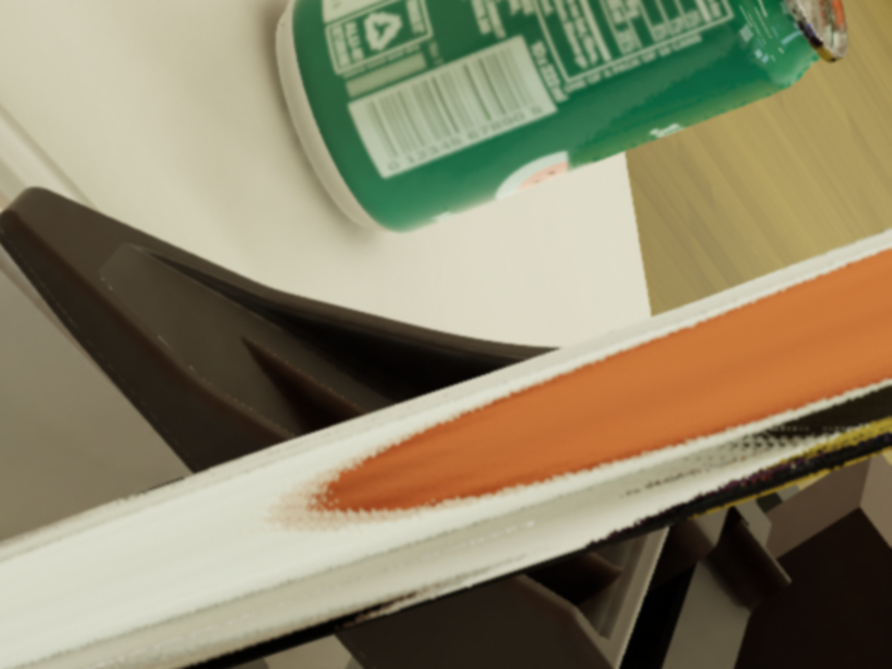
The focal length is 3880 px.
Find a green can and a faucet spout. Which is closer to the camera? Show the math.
Green can: at (592, 65), depth ≈ 76.7 cm
Faucet spout: at (282, 546), depth ≈ 33.0 cm
Comparison: 33.0 < 76.7
Answer: faucet spout
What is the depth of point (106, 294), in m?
0.41
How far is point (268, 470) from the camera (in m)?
0.33
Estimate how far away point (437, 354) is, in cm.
45.4
